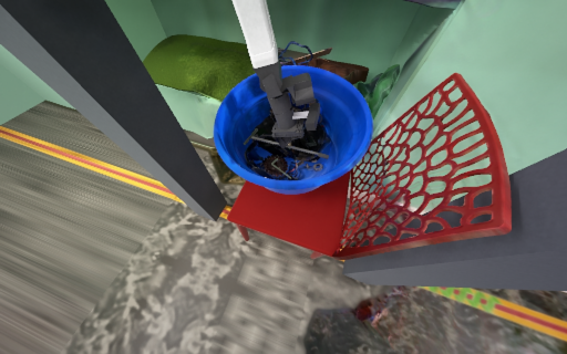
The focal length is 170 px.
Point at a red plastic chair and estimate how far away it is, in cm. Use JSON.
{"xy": [258, 209], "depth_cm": 66.9}
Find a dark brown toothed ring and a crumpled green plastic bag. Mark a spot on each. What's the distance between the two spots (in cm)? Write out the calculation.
Dark brown toothed ring: pixel (279, 163), depth ≈ 72.4 cm
Crumpled green plastic bag: pixel (391, 76), depth ≈ 69.3 cm
Gap in the image plane ≈ 57.6 cm
Depth gap = 72.4 − 69.3 = 3.1 cm
Total distance = √(gap in the image plane² + depth gap²) = √(57.6² + 3.1²) = 57.7 cm
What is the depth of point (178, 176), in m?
0.647
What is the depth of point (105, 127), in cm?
45.8
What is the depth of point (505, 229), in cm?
21.5
